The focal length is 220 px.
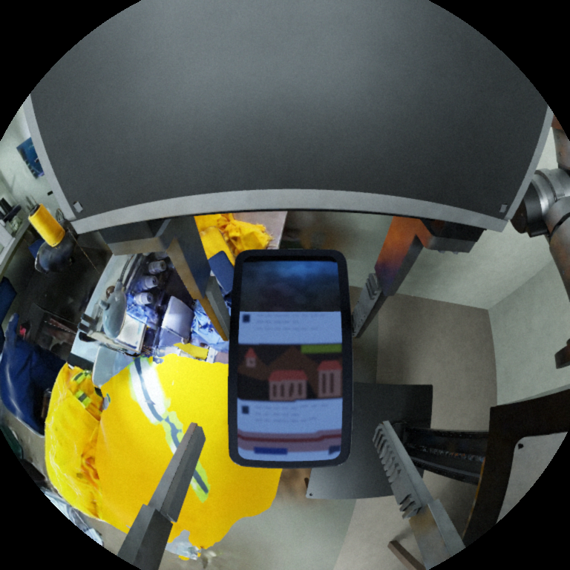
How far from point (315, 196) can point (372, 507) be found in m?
1.47

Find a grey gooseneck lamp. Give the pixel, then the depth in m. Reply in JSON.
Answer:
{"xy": [117, 304], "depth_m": 0.238}

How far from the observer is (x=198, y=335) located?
0.47m

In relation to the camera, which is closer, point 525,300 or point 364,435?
point 364,435

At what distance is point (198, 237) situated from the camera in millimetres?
94

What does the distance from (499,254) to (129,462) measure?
1714mm

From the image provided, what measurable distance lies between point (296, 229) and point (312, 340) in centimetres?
94.5

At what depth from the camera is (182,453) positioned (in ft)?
0.24

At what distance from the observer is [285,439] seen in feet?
0.38

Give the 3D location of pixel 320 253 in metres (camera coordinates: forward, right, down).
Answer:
(0.154, 0.025, -0.022)

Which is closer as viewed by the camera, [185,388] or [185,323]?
[185,388]

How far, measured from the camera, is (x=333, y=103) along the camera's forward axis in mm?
32

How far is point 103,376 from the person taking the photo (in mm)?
328

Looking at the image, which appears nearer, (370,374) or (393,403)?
(393,403)

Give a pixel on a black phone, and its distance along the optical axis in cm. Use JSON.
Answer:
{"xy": [268, 359], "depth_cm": 13.2}

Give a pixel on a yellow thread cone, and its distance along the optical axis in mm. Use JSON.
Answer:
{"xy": [54, 228], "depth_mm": 285}

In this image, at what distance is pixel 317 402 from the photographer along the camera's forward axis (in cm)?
12.2

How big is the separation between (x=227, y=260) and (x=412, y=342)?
1226mm

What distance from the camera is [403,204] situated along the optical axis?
50 mm

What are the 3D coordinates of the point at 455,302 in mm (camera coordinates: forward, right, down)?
(1296, 1272, 130)
